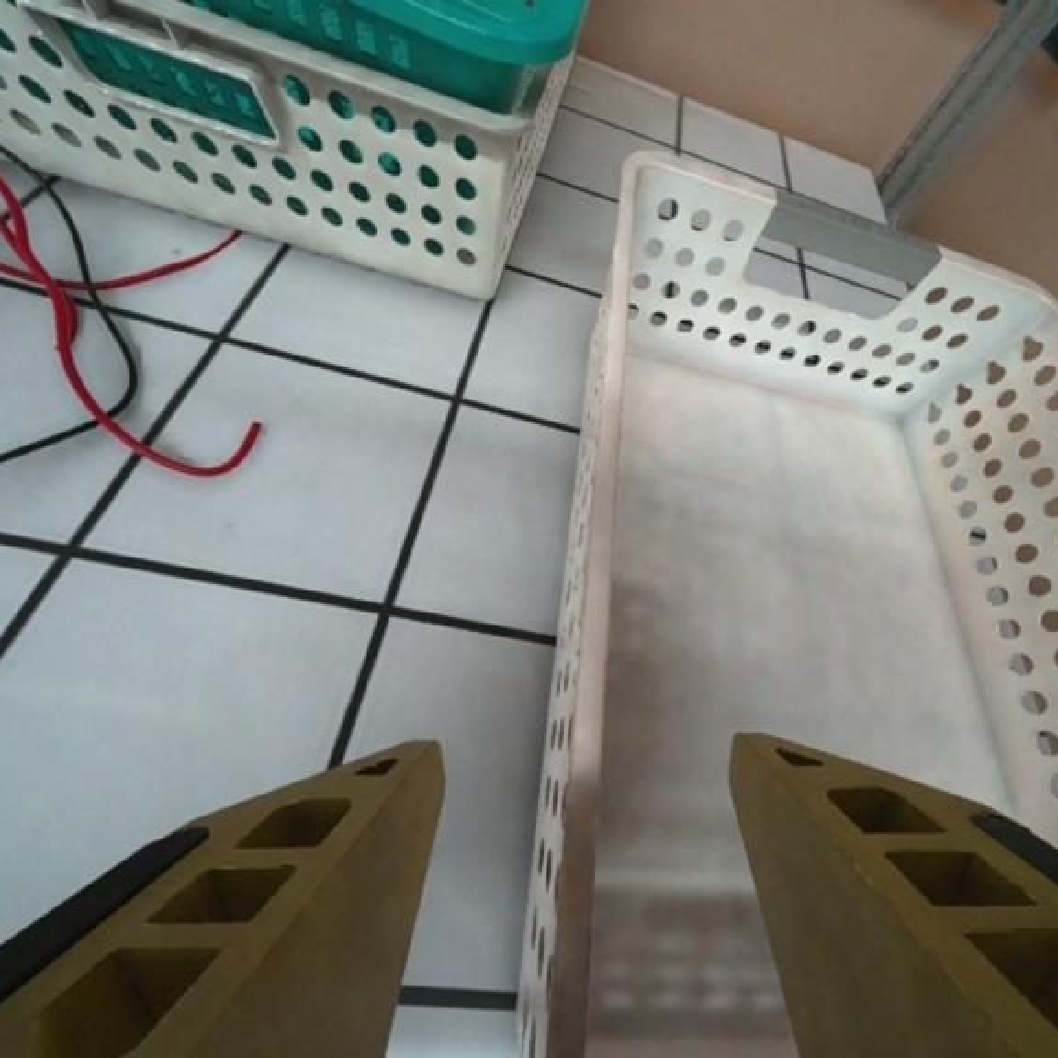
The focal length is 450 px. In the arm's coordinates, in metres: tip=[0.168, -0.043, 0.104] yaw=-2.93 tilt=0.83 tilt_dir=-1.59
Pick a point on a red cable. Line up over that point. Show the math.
Red cable: pixel (79, 388)
Spot straight below the gripper: (577, 754)
Error right in the image: about -0.162 m
Error up in the image: about 0.114 m
Image right, in the arm's axes = (cos(yaw), sin(yaw)) = (cos(-2.93), sin(-2.93)) = (-0.978, -0.210)
Image up, in the arm's axes = (-sin(yaw), cos(yaw)) = (0.210, -0.978)
Move = error right * image right + error up * image up = -0.162 * (-0.978, -0.210) + 0.114 * (0.210, -0.978) = (0.182, -0.077) m
New position = tip + move = (0.168, -0.043) + (0.182, -0.077) = (0.350, -0.120) m
Length of the move = sqrt(0.182^2 + (-0.077)^2) = 0.198 m
Lined up to begin with (within 0.02 m)? 0.198 >= 0.02, so no
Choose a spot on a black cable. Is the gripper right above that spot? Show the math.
Black cable: pixel (100, 305)
Spot straight below the gripper: (577, 754)
Error right in the image: about -0.178 m
Error up in the image: about 0.160 m
Image right, in the arm's axes = (cos(yaw), sin(yaw)) = (cos(-2.93), sin(-2.93)) = (-0.978, -0.210)
Image up, in the arm's axes = (-sin(yaw), cos(yaw)) = (0.210, -0.978)
Move = error right * image right + error up * image up = -0.178 * (-0.978, -0.210) + 0.160 * (0.210, -0.978) = (0.208, -0.119) m
New position = tip + move = (0.168, -0.043) + (0.208, -0.119) = (0.376, -0.162) m
Length of the move = sqrt(0.208^2 + (-0.119)^2) = 0.240 m
Lined up (within 0.02 m)? 0.240 >= 0.02, so no
